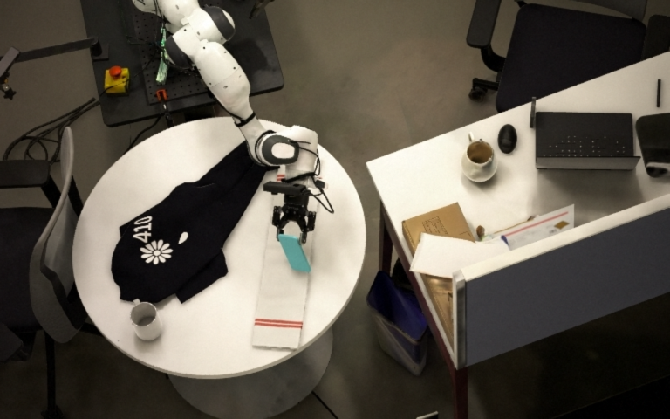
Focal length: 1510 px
Input: Is the phone located at (x=292, y=255) more distant from the camera than 9 metres? Answer yes or no.
Output: no
Input: Depth of the bin located at (x=402, y=344) from the viewer (m)?
Output: 5.01 metres
Input: How far off is the spot at pixel (x=201, y=219) from whoever took this picture (m)?
Output: 4.72 metres
